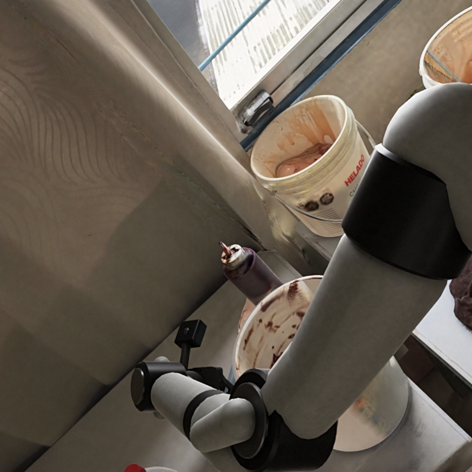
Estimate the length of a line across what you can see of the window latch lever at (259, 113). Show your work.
Actual span ≈ 5.5 cm
Edge pixels: (249, 124), (271, 102)
Span in pixels = √((271 - 249)² + (124 - 102)²) = 31 px
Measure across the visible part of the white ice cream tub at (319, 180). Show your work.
Actual span ≈ 18.7 cm
Edge pixels: (284, 203), (356, 120)
Span in pixels = √((356 - 284)² + (203 - 120)²) = 110 px
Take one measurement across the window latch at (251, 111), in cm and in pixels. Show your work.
Actual span ≈ 7.0 cm
Edge pixels: (241, 122), (269, 94)
Span in pixels = √((269 - 241)² + (122 - 94)²) = 40 px
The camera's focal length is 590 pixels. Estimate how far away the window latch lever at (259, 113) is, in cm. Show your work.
Depth = focal length × actual span / span in pixels = 590 × 5.5 / 31 = 104.7 cm
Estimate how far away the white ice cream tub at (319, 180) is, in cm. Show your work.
Depth = focal length × actual span / span in pixels = 590 × 18.7 / 110 = 100.3 cm
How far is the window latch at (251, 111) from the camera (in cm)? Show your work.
Depth = focal length × actual span / span in pixels = 590 × 7.0 / 40 = 103.2 cm
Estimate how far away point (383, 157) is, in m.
0.37
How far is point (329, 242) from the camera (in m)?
1.12
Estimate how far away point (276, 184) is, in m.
1.01
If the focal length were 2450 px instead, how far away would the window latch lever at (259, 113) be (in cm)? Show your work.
Depth = focal length × actual span / span in pixels = 2450 × 5.5 / 31 = 434.7 cm
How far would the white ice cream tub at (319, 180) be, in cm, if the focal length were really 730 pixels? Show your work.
Depth = focal length × actual span / span in pixels = 730 × 18.7 / 110 = 124.1 cm
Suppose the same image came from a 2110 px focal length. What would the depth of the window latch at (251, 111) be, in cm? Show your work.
Depth = focal length × actual span / span in pixels = 2110 × 7.0 / 40 = 369.2 cm
